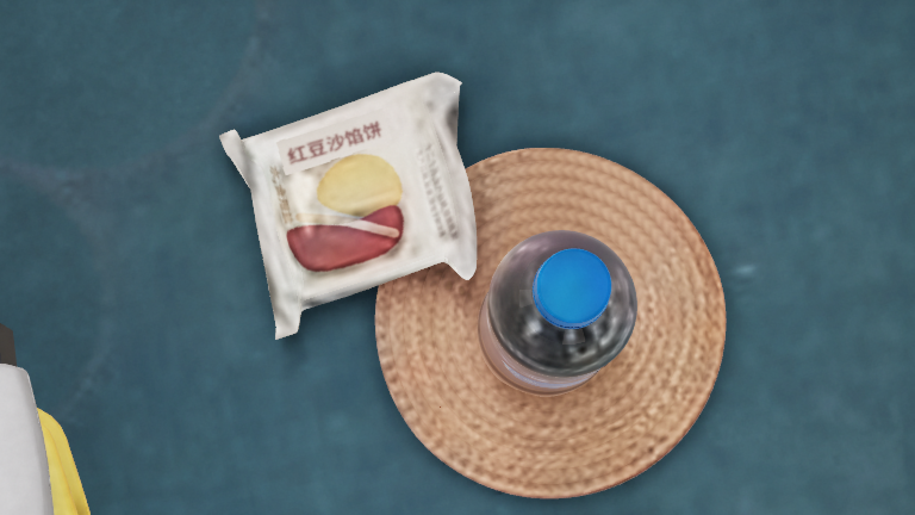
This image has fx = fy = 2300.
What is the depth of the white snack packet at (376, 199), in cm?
102.2
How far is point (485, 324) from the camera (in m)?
0.951
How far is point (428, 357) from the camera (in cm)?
102.2
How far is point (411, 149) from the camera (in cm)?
101.3
